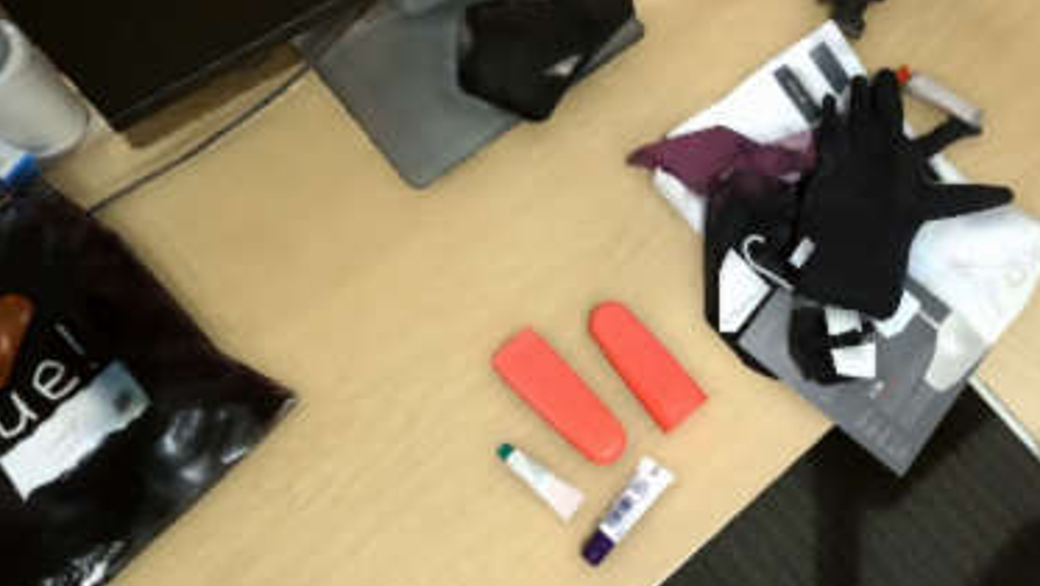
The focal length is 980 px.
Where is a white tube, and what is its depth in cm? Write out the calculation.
Location: (628, 512)
Edges: (593, 566), (659, 466)
Size in the image = √((659 - 593)² + (566 - 466)²) = 120 px
Actual size ≈ 8.3 cm
Depth = focal length · actual size / size in the image = 980 · 8.3 / 120 = 67.8 cm
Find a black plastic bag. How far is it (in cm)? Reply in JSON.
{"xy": [118, 431], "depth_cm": 68.7}
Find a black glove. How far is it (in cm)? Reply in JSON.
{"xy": [876, 163], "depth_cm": 77.7}
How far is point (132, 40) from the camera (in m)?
0.583
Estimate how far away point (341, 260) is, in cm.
77.3
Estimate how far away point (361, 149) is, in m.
0.815
